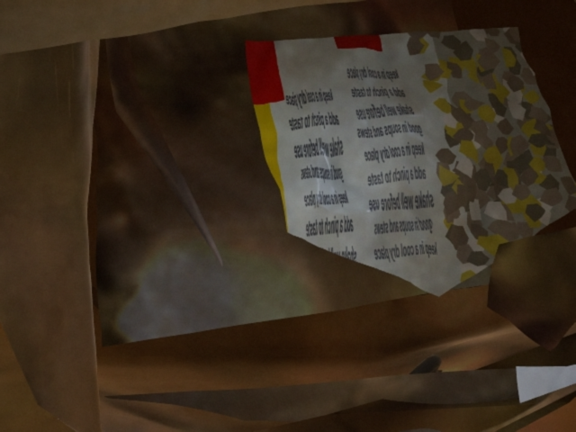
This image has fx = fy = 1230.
Please tell me whether the packet at <348, 116> or the spot at pixel <445, 365> is farther from the camera.
(1) the spot at pixel <445, 365>
(2) the packet at <348, 116>
Answer: (1) the spot at pixel <445, 365>
Quick check: how far is the packet at <348, 116> from the spot at pixel <486, 334>?
(1) 12.5 cm
(2) 22.0 cm
Answer: (2) 22.0 cm
Which is farther away in this picture, the spot at pixel <486, 334> or the spot at pixel <169, 207>?
(1) the spot at pixel <486, 334>
(2) the spot at pixel <169, 207>
Answer: (1) the spot at pixel <486, 334>
How far back from the spot at pixel <392, 159> is the spot at pixel <552, 21> along the optical axis?
(1) 27.3 cm
(2) 13.2 cm
(3) 19.0 cm
Answer: (1) 27.3 cm
Does the spot at pixel <457, 315> lie beyond 200 cm of the camera?
(1) Yes
(2) No
Answer: (2) No
